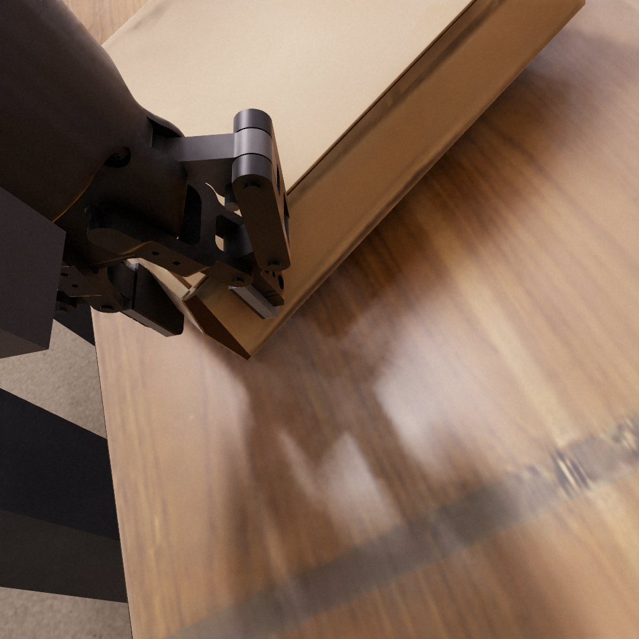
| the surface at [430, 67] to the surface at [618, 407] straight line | 17 cm |
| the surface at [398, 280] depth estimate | 32 cm |
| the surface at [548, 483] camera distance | 25 cm |
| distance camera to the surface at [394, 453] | 28 cm |
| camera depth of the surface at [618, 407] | 25 cm |
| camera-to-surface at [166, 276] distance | 26 cm |
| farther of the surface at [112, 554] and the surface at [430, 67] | the surface at [112, 554] |
